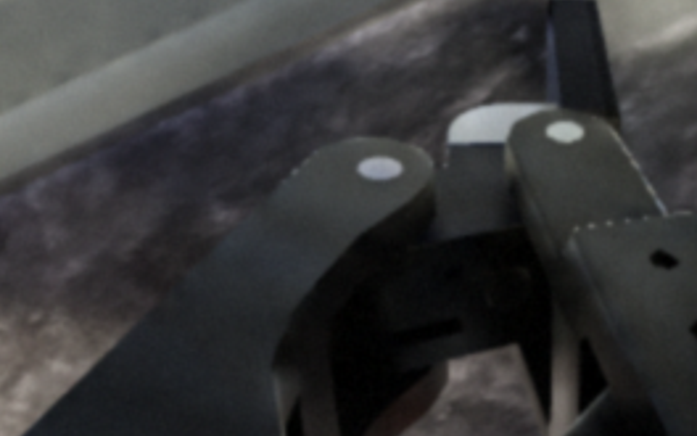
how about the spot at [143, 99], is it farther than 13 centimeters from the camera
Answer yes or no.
yes
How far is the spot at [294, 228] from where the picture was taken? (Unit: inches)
Roughly 4.3 inches.
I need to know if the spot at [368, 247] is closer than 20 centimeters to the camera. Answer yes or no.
yes
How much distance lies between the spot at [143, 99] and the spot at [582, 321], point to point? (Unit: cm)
About 11.2 centimeters.
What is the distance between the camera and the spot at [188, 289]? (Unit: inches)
Its depth is about 4.1 inches.
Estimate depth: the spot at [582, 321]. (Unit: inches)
The camera is 3.8 inches from the spot at [582, 321].
